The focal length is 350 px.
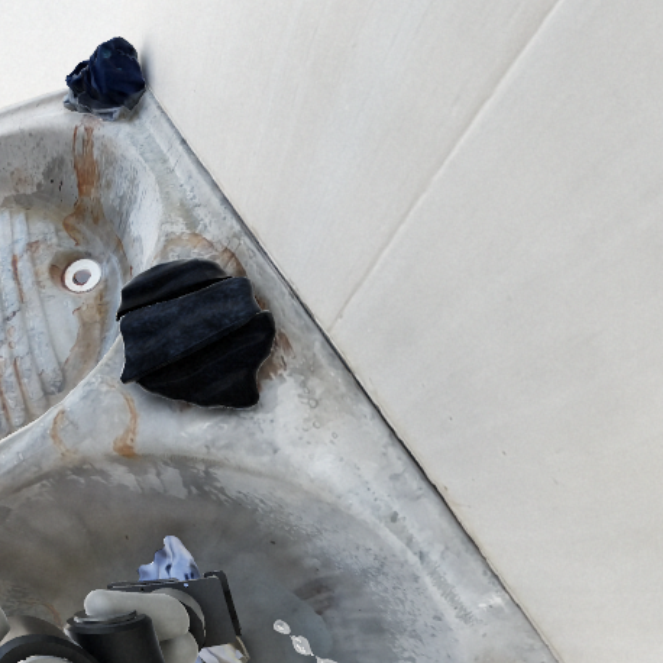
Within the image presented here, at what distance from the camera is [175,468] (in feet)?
0.896

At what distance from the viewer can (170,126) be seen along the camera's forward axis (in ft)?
1.253

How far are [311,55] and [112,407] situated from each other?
29.6 centimetres

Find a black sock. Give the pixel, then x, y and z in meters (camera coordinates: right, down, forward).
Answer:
(233,303), at (-0.083, -0.024, 0.293)

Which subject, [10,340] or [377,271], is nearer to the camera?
[377,271]

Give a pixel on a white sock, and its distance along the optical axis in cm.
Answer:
[212,655], 28.9 cm

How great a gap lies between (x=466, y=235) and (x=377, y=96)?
0.290ft

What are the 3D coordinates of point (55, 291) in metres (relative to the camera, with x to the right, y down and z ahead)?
(-0.388, -0.060, 0.391)

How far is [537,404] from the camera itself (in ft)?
0.526

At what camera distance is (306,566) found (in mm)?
359

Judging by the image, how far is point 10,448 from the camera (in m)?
0.195

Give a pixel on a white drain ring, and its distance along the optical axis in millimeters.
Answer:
(81, 285), 437 millimeters

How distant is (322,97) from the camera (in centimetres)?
18.7

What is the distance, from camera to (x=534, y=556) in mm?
194

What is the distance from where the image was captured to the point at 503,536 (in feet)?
0.709

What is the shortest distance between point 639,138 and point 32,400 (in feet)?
1.754

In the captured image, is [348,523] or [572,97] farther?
[348,523]

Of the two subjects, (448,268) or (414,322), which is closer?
(448,268)

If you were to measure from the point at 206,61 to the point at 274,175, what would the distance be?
0.164m

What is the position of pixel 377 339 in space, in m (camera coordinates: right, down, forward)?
(0.032, 0.006, 0.247)
